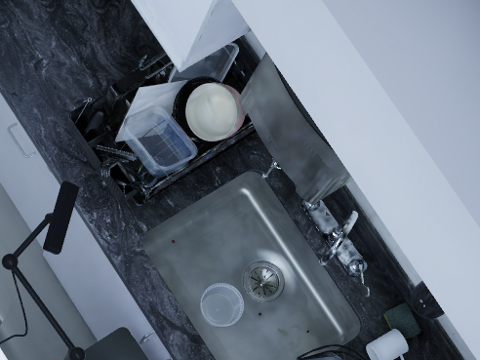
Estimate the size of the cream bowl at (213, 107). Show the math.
Physical size ≈ 15.1 cm
Edges: (212, 82), (212, 141)
Apparent size = 141 − 82 = 59 px
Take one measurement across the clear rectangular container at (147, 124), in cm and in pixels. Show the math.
Physical size ≈ 18.2 cm
Edges: (136, 113), (180, 168)
Apparent size = √((180 − 136)² + (168 − 113)²) = 70 px
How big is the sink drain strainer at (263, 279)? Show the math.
Physical size ≈ 8.0 cm
Edges: (263, 267), (263, 296)
Apparent size = 296 − 267 = 29 px
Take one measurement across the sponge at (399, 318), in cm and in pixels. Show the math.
Physical size ≈ 8.8 cm
Edges: (394, 307), (409, 337)
Apparent size = √((409 − 394)² + (337 − 307)²) = 34 px
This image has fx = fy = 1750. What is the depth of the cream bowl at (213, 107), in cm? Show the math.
Distance from the camera = focal length × physical size / apparent size = 1750 × 15.1 / 59 = 447.9 cm
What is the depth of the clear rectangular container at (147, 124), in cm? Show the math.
Distance from the camera = focal length × physical size / apparent size = 1750 × 18.2 / 70 = 455.0 cm
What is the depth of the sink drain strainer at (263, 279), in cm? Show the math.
Distance from the camera = focal length × physical size / apparent size = 1750 × 8.0 / 29 = 482.8 cm
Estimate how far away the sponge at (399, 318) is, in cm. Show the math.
Distance from the camera = focal length × physical size / apparent size = 1750 × 8.8 / 34 = 452.9 cm
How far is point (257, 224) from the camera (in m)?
4.776
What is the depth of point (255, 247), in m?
4.760
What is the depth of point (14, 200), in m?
5.342
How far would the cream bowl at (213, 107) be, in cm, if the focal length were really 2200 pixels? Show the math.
Distance from the camera = focal length × physical size / apparent size = 2200 × 15.1 / 59 = 563.1 cm
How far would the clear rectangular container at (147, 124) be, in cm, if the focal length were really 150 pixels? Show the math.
Distance from the camera = focal length × physical size / apparent size = 150 × 18.2 / 70 = 39.0 cm
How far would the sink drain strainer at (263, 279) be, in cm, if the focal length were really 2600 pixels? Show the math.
Distance from the camera = focal length × physical size / apparent size = 2600 × 8.0 / 29 = 717.2 cm
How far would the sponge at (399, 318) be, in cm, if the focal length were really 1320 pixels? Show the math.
Distance from the camera = focal length × physical size / apparent size = 1320 × 8.8 / 34 = 341.6 cm
